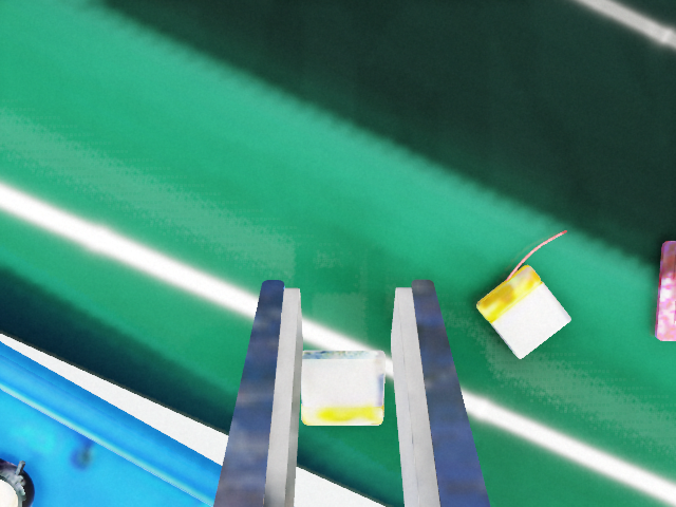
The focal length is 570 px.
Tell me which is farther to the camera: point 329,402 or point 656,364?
point 656,364

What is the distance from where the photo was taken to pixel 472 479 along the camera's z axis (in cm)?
8.3

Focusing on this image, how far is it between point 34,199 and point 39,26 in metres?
0.048

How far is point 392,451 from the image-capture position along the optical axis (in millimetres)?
170

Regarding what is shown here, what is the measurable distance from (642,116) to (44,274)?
175 mm

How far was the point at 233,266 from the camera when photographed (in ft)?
0.541

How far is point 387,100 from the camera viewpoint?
160mm

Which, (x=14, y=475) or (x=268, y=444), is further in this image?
(x=14, y=475)

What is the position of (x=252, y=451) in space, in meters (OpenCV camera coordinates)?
(-0.013, 0.030, 0.086)

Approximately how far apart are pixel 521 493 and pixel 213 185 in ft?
0.420

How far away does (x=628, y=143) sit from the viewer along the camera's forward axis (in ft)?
0.527

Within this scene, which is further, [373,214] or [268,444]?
[373,214]

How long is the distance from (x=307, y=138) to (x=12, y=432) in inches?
4.57

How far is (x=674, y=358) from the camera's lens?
166mm

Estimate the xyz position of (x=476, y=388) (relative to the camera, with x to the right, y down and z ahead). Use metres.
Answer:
(0.041, 0.039, 0.168)

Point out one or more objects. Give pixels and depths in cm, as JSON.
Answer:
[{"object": "battery", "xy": [353, 396], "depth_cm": 12.8}]

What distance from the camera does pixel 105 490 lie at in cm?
16.1

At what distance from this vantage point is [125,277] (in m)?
0.165
